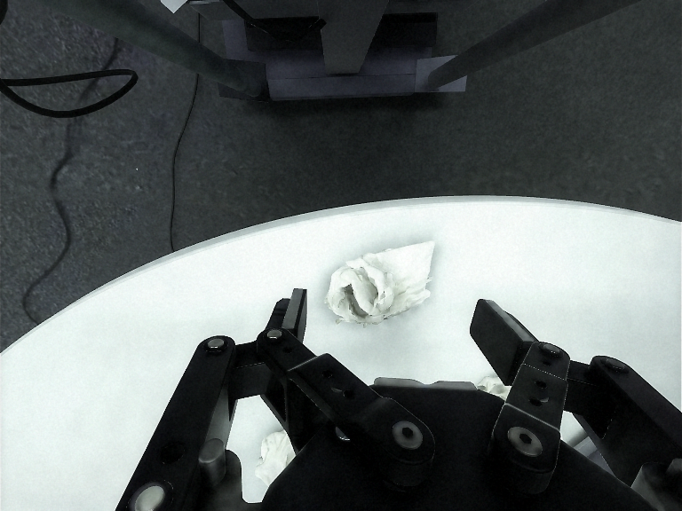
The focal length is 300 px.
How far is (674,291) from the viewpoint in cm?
22.1

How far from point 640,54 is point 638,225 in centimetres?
95.5

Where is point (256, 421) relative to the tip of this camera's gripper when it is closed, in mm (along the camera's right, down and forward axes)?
(-97, 118, 91)

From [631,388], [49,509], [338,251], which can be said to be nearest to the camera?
[631,388]

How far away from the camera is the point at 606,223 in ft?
0.656

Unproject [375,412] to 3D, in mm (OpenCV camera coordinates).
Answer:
(8, 36, 69)

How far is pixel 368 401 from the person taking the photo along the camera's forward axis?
7.5 cm

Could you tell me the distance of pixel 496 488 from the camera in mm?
64

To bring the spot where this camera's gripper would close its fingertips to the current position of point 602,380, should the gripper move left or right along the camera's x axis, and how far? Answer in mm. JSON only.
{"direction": "right", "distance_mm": 62}

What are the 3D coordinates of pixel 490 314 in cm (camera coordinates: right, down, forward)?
(6.8, 2.7, 13.8)

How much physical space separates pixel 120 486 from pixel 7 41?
108.3 centimetres

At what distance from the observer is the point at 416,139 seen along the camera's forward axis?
0.857 metres

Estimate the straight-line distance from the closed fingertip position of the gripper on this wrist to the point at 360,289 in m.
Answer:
0.016

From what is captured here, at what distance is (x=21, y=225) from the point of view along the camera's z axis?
0.931 metres

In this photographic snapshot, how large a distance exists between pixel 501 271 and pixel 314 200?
0.754m

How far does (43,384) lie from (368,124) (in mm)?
822

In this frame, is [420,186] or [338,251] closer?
[338,251]

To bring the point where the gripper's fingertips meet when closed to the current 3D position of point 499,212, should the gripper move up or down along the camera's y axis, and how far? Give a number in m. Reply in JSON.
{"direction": "up", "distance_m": 0.051}

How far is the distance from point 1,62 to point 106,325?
1039 millimetres

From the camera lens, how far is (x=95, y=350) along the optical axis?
22.7 cm

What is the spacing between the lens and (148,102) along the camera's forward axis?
31.96 inches

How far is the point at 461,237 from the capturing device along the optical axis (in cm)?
20.1

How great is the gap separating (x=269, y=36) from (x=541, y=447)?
2.748ft

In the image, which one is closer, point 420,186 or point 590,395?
point 590,395

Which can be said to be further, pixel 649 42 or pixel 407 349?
pixel 649 42

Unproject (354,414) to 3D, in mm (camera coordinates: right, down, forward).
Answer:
(3, 37, 71)

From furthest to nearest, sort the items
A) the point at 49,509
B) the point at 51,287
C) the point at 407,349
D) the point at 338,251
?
the point at 51,287 → the point at 49,509 → the point at 407,349 → the point at 338,251
